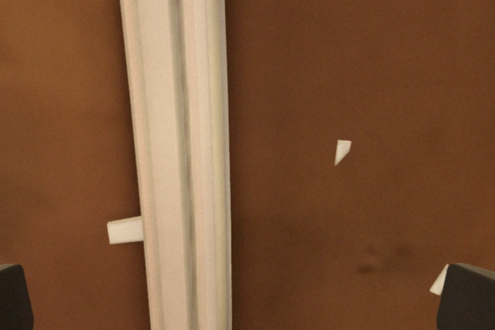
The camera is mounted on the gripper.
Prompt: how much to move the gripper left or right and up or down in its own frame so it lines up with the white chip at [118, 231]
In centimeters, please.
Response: Left by 3.4 cm; down by 1.2 cm.

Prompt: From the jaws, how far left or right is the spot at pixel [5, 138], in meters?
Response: Left by 0.063 m.

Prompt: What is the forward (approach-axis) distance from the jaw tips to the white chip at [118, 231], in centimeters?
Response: 4.7 cm.

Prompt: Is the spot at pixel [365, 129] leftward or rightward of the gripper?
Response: Right.

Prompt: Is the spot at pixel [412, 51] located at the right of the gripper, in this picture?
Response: Yes.

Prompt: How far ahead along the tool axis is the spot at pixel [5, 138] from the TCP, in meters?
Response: 0.050 m.

